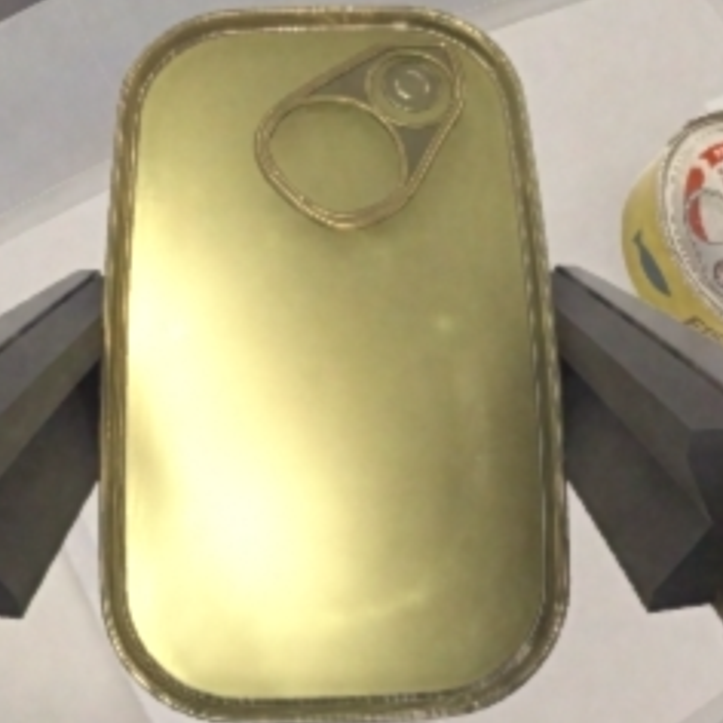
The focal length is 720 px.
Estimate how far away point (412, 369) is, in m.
0.091
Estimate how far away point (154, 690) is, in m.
0.080
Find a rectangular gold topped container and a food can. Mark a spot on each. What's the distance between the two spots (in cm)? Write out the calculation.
Rectangular gold topped container: pixel (356, 240), depth ≈ 9.5 cm
Food can: pixel (700, 206), depth ≈ 19.0 cm
Offset across the image ≈ 11.6 cm
Depth offset = 19.0 - 9.5 = 9.5 cm
Distance = sqrt(offset across the image^2 + depth offset^2) = sqrt(11.6^2 + 9.5^2) = 15.0 cm
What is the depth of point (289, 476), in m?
0.089
